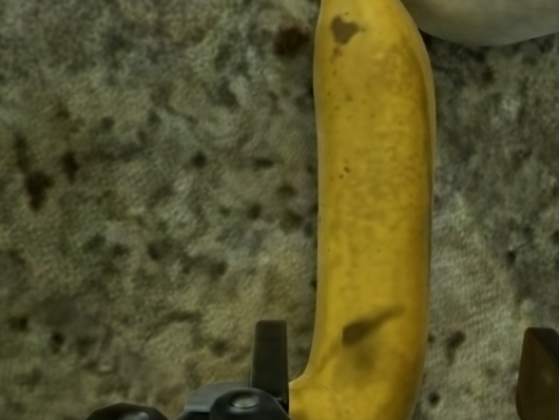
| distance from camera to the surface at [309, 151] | 24 centimetres |
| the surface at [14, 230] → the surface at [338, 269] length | 9 centimetres |
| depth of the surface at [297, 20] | 23 centimetres |
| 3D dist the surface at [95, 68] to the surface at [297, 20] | 7 centimetres |
